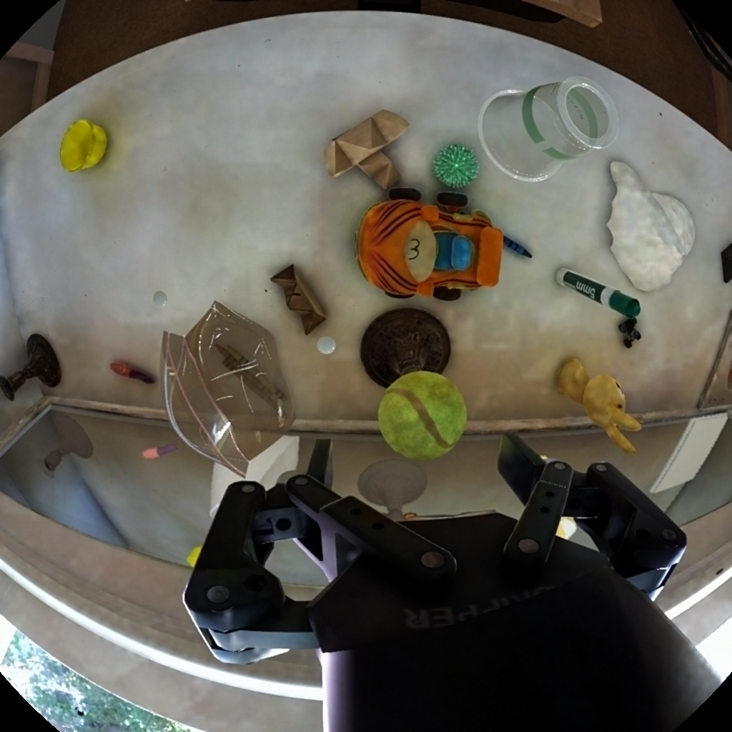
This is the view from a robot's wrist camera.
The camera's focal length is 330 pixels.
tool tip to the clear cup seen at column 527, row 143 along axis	0.068 m
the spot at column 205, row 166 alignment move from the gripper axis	left: 0.178 m, then up: 0.210 m
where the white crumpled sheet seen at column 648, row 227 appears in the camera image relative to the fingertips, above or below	above
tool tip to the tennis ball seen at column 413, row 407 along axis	0.040 m
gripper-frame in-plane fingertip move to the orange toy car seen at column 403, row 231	right: 0.003 m, then up: 0.125 m
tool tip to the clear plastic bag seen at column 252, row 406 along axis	0.123 m
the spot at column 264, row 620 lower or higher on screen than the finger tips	lower
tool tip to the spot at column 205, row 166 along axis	0.132 m
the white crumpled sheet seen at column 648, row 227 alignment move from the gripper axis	right: 0.250 m, then up: 0.161 m
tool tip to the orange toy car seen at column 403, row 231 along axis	0.089 m
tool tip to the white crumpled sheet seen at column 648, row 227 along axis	0.078 m
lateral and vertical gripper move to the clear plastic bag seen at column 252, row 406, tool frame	left: 0.129 m, then down: 0.023 m
